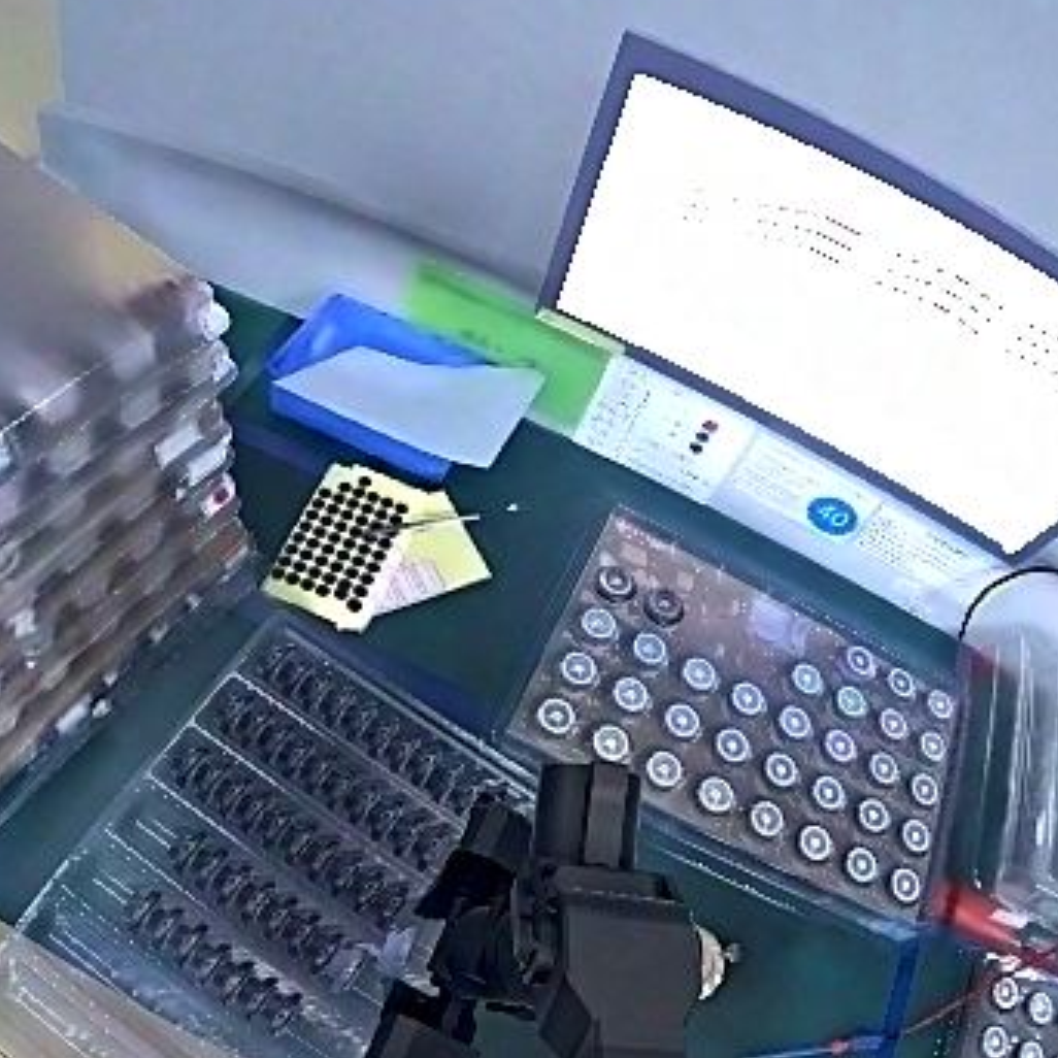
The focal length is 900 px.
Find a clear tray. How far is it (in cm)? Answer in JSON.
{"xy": [722, 595], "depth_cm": 84.2}
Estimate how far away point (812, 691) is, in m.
0.791
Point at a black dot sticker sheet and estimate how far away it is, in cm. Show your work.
Location: (344, 570)
Endpoints: (300, 520), (395, 568)
Size in pixels = √((395 - 300)² + (568 - 520)²) = 106 px
True size ≈ 9.9 cm
Distance = focal length · true size / size in pixels = 900 · 9.9 / 106 = 84.1 cm
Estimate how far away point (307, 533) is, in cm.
78.9
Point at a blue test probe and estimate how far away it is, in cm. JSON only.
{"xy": [852, 1044], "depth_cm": 67.7}
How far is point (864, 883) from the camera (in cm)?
71.7
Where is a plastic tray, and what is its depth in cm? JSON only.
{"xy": [29, 447], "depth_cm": 43.0}
